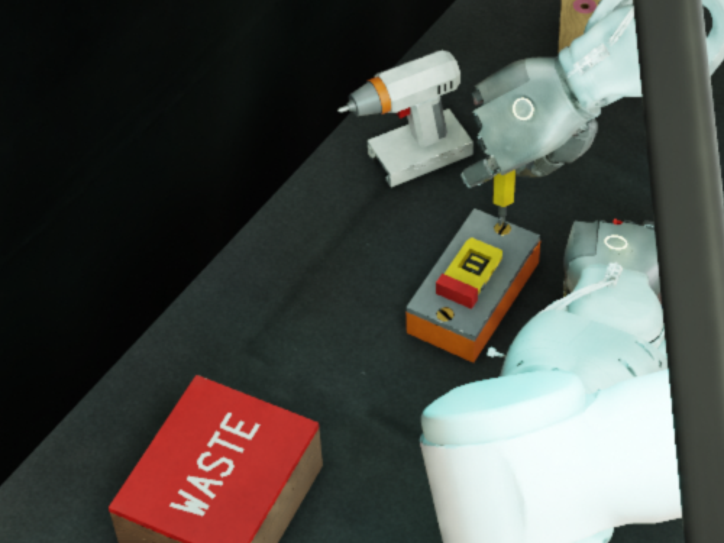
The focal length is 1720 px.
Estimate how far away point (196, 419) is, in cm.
152.5
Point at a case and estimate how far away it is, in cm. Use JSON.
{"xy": [446, 338], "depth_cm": 164.8}
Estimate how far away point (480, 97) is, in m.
1.556
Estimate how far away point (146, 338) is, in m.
1.669
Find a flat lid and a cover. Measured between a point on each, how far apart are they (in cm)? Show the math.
Flat lid: pixel (212, 453), depth: about 150.2 cm
Cover: pixel (449, 287), depth: about 163.7 cm
Difference in the image plane: about 24.7 cm
Depth difference = 163.7 - 150.2 = 13.5 cm
Total distance = sqrt(difference in the image plane^2 + depth difference^2) = sqrt(24.7^2 + 13.5^2) = 28.1 cm
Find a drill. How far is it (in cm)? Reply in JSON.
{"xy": [426, 116], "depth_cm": 176.6}
